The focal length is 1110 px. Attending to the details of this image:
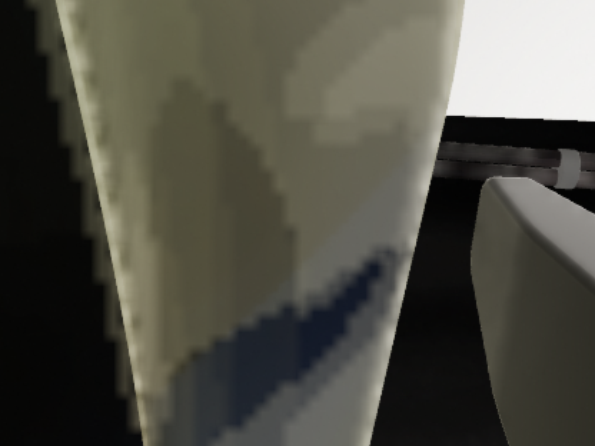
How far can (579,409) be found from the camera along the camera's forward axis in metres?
0.088

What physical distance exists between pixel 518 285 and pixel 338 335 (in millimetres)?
16

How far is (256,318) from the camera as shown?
0.276 ft

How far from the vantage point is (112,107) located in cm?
6.2

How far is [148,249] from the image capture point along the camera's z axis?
6.9 cm

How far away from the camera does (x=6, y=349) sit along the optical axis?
59 millimetres

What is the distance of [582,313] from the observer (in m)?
0.087

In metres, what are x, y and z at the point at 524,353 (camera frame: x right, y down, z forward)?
(0.019, 0.011, 0.098)

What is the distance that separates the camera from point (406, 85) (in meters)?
0.085

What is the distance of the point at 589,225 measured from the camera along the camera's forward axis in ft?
0.318

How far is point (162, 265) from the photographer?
0.232 ft

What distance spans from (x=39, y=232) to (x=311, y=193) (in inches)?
1.10

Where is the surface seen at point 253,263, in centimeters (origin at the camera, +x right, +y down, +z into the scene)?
(-0.3, 0.3, 7.9)

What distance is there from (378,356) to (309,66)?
5.1 centimetres

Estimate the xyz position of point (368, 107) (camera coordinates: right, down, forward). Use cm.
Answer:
(0.5, -0.8, 8.1)
